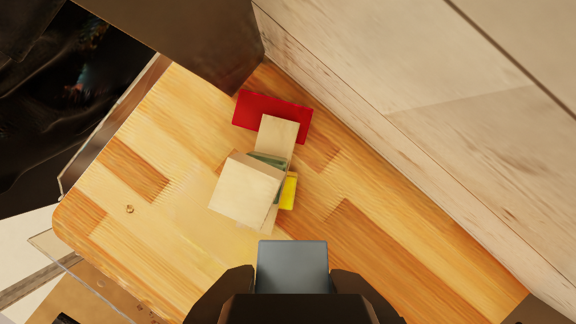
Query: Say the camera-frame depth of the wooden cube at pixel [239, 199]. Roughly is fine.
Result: 16 centimetres
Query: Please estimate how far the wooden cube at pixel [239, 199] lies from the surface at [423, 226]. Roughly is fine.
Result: 20 centimetres
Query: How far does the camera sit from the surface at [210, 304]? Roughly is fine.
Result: 10 centimetres
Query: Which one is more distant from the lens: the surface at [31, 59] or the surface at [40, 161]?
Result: the surface at [40, 161]
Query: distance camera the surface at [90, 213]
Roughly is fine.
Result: 29 centimetres
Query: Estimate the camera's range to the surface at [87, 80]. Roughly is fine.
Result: 44 centimetres
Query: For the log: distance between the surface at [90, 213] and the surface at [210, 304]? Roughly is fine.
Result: 25 centimetres
